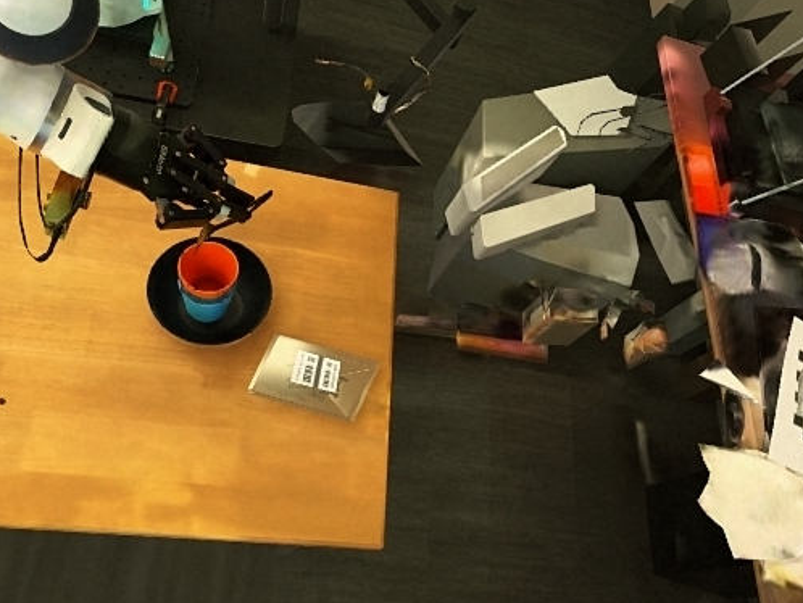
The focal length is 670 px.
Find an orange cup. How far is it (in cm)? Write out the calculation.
Location: (202, 281)
Edges: (179, 270), (238, 270)
Size in pixels = 238 - 179 = 59 px
Actual size ≈ 7.8 cm
Distance = focal length × actual size / size in pixels = 670 × 7.8 / 59 = 88.6 cm
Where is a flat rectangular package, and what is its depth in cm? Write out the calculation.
Location: (289, 361)
Edges: (261, 362), (367, 392)
Size in pixels = √((367 - 261)² + (392 - 362)²) = 110 px
Actual size ≈ 16.1 cm
Distance = focal length × actual size / size in pixels = 670 × 16.1 / 110 = 98.1 cm
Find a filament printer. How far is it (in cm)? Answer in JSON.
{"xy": [761, 145], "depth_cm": 142.0}
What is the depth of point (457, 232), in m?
1.739
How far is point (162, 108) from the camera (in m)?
1.081
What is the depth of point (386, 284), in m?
1.109
